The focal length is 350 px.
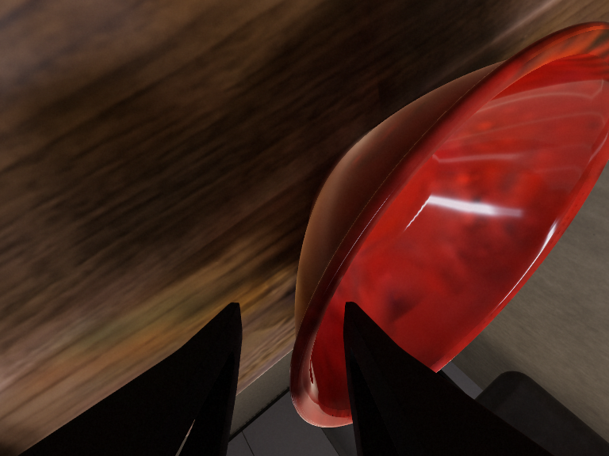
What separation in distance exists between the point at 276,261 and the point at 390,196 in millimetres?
92

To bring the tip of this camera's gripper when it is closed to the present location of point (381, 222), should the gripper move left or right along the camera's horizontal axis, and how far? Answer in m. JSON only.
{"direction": "right", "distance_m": 0.043}

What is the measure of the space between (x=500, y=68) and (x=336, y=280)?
0.055m

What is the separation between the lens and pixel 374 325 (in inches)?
3.61

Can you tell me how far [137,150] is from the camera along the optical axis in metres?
0.097

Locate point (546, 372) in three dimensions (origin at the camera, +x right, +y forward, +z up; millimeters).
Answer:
(1083, 1586, -647)

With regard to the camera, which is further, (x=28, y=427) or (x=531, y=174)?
(x=531, y=174)

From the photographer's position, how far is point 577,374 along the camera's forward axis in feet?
4.615

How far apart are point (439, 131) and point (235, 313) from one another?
74mm

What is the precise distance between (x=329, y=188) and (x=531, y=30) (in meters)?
0.145

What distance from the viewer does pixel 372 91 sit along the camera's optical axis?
13.4 cm

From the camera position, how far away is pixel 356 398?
96mm

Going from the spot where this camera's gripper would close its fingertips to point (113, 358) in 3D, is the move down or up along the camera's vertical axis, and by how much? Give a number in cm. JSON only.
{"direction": "down", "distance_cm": 2.0}

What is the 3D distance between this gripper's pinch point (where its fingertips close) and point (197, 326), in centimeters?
5.6

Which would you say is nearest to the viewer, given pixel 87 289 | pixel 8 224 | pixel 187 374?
pixel 187 374

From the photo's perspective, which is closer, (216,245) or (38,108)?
(38,108)

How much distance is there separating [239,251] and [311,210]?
34 mm

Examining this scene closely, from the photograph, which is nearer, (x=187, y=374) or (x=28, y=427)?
(x=187, y=374)

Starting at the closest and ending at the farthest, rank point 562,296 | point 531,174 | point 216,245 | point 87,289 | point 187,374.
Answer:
1. point 187,374
2. point 87,289
3. point 216,245
4. point 531,174
5. point 562,296

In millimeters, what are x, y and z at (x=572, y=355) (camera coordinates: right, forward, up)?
(1026, 1356, -489)

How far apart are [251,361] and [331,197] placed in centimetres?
12.5

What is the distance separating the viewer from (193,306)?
14.3 centimetres

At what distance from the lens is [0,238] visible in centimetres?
9.0

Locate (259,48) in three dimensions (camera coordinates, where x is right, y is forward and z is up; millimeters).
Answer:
(-13, 101, 51)

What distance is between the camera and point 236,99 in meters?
0.106

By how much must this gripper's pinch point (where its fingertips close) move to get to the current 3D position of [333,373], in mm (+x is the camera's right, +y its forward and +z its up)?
(16, 30, -31)

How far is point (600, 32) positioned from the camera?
8.5cm
